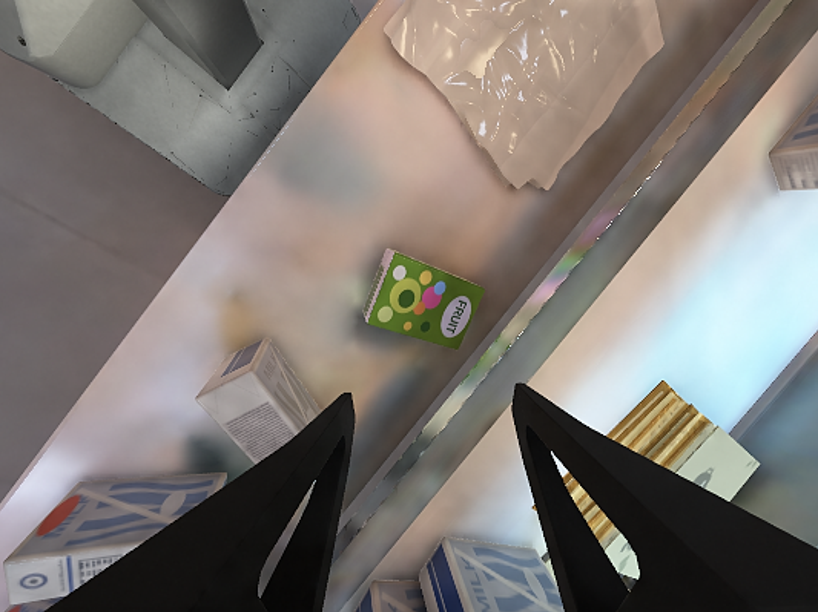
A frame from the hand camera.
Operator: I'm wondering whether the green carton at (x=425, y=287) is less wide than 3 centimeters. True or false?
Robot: false
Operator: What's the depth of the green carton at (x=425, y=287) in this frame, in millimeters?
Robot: ~248 millimeters
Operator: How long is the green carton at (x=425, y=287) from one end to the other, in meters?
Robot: ~0.095 meters
